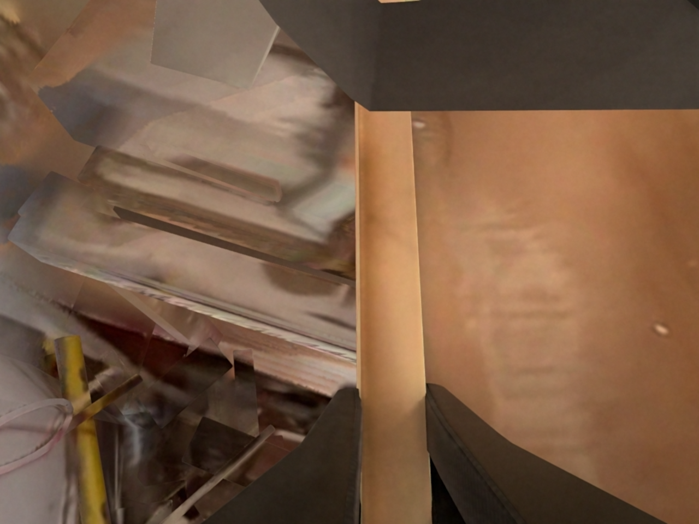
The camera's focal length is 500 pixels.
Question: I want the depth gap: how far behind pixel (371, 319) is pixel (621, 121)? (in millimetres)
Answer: 65 millimeters

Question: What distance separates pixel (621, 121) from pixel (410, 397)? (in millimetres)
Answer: 131 millimeters

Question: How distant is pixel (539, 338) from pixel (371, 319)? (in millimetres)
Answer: 64 millimeters

